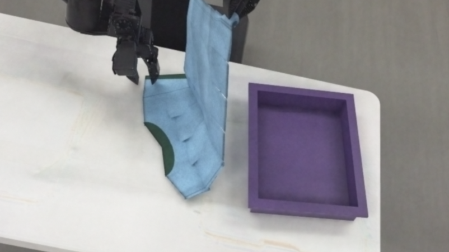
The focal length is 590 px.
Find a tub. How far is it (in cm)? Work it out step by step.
Position in the image: (305, 168)
Endpoints: (248, 151), (360, 151)
Apparent span = 360 - 248 = 112 px
Actual span ≈ 27.7 cm
Depth = focal length · actual span / apparent span = 590 · 27.7 / 112 = 145.9 cm
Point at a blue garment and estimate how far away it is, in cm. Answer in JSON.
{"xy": [193, 130], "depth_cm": 141.6}
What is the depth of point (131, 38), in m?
1.290
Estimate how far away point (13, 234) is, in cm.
123.6
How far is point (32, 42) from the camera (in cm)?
152.4
